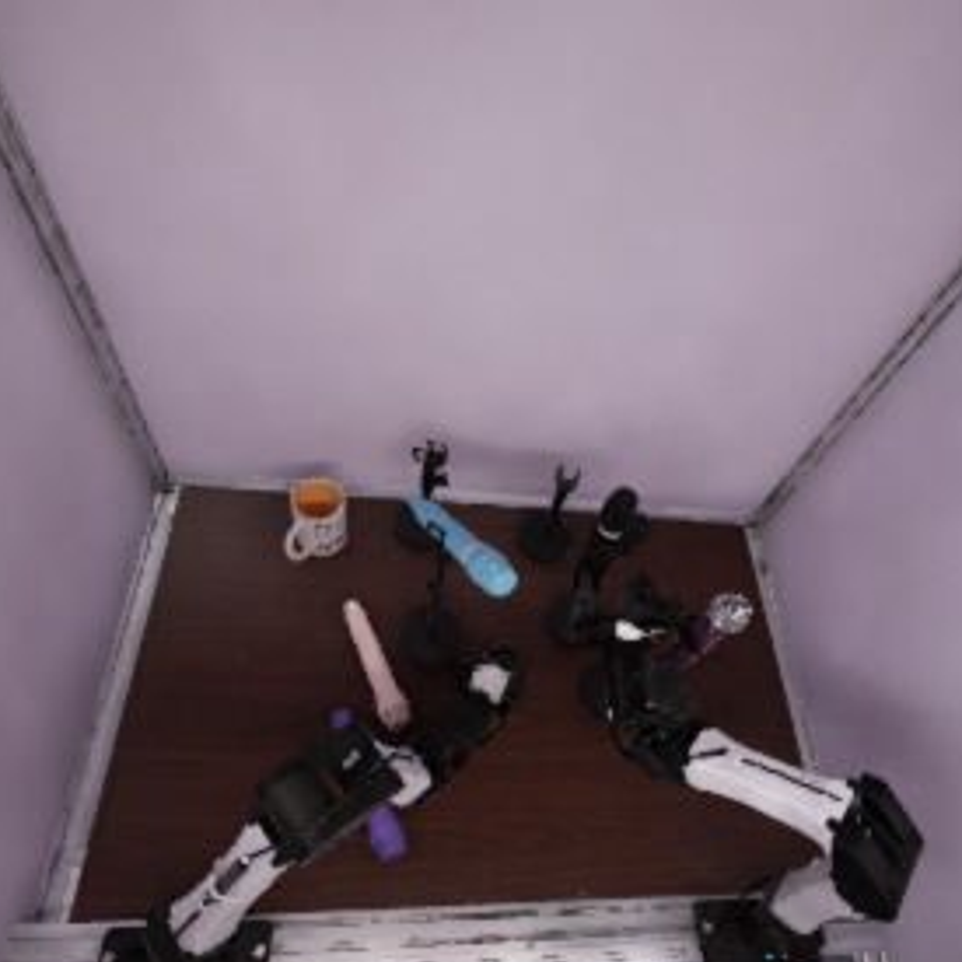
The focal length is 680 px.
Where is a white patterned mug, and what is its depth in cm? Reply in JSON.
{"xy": [330, 536], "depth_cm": 117.3}
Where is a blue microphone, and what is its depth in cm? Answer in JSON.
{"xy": [477, 557], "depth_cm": 81.7}
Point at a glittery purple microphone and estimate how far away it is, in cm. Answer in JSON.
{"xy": [715, 627], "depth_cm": 87.5}
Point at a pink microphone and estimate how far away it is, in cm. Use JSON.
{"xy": [369, 648], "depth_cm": 111.0}
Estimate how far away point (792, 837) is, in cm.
112.8
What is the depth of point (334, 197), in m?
0.839
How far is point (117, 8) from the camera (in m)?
0.667
